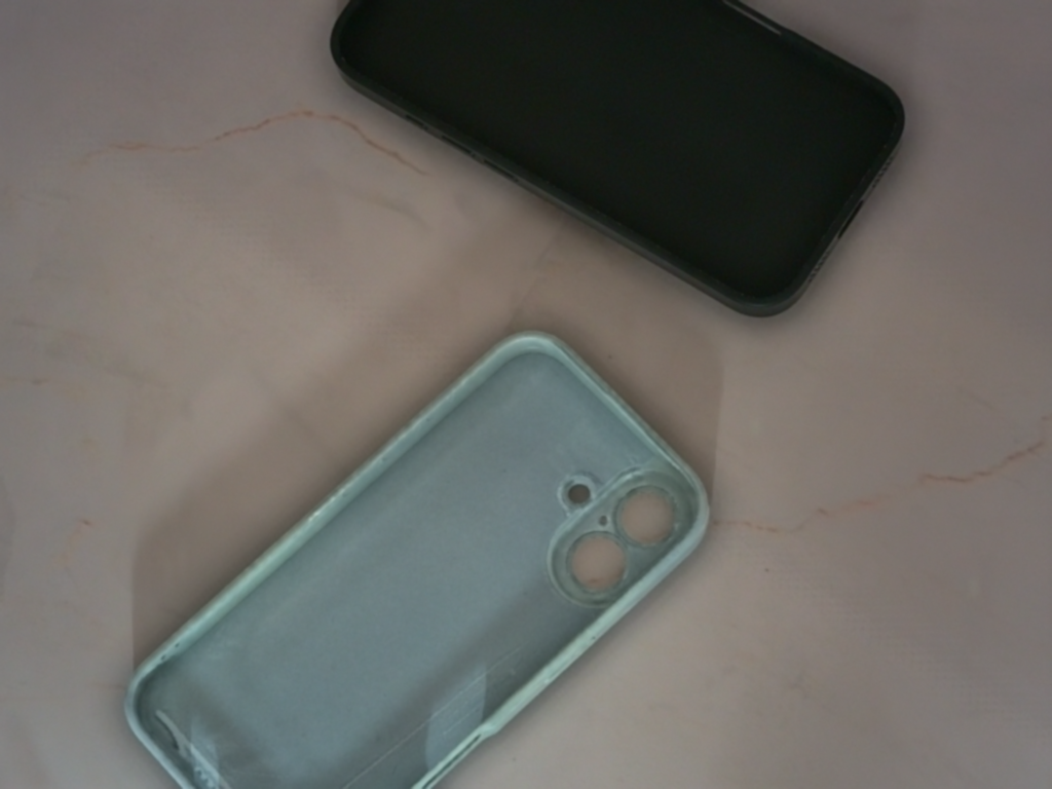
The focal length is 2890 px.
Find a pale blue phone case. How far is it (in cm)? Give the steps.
Pixel: (487, 521)
Endpoints: (321, 500), (514, 714)
Size in the image = √((514 - 321)² + (714 - 500)²) = 288 px
Actual size ≈ 7.6 cm
Distance from the camera = focal length × actual size / size in the image = 2890 × 7.6 / 288 = 76.3 cm
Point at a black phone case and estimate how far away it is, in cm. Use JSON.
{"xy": [808, 136], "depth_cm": 78.1}
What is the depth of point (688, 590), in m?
0.75
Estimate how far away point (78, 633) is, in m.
0.76
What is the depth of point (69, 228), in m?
0.80
